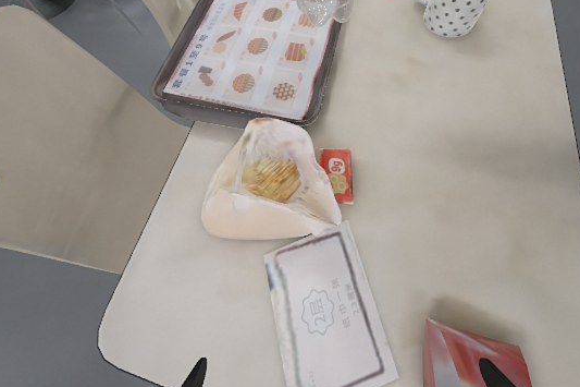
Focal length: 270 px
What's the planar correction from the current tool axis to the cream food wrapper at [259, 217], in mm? It's 71 mm to the left and 79 mm down.
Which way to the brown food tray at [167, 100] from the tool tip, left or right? From what I can see, left.
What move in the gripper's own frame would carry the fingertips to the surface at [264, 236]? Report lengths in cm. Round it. The fingertips will meet the surface at [264, 236] after a gripper-frame move of 7 cm to the left, 12 cm down and 22 cm forward.
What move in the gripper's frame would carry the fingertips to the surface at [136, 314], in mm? The TCP reaches the surface at [136, 314] after a tool-frame translation of 224 mm to the left, 196 mm down and 169 mm forward.
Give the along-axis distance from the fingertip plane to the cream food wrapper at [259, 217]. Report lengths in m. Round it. About 0.20 m.
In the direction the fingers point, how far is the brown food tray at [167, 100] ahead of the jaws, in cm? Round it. Still 37 cm.
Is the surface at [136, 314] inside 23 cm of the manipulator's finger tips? No.
